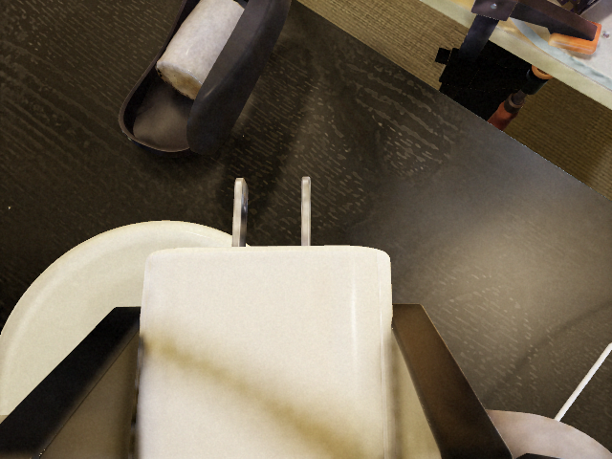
The camera is separated from the white power adapter at pixel x=314, y=343 by 2.4 inches.
Comparing how far the white charging cable at pixel x=599, y=363 and pixel x=581, y=159 are from the camera, the farther is pixel x=581, y=159.
Pixel x=143, y=377 is at a depth of 2.5 inches.
Pixel x=78, y=188 sits 14.4 inches from the camera.
Depth-wise, of pixel x=160, y=388 and pixel x=305, y=164, the nearer is pixel x=160, y=388.
The direct distance between the white power adapter at pixel x=314, y=343 and pixel x=305, y=164 works out to 12.3 inches.
